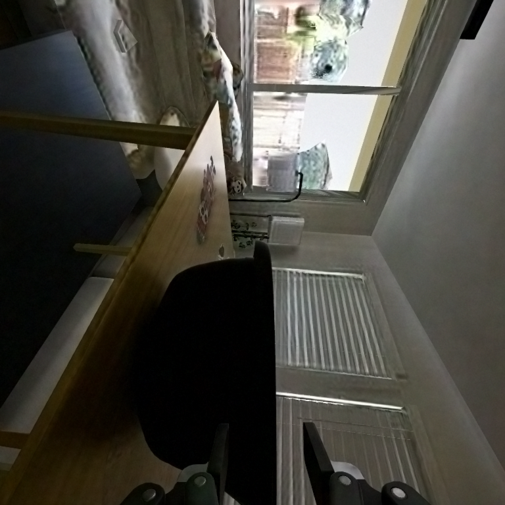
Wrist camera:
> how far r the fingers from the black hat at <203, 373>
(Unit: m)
0.079
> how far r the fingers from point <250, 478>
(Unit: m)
0.082
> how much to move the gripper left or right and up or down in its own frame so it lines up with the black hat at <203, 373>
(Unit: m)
left: 0.050; up: 0.013
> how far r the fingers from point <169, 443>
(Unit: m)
0.129
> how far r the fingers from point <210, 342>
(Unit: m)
0.085
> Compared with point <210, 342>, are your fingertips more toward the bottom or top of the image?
bottom
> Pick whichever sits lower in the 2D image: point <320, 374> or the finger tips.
the finger tips
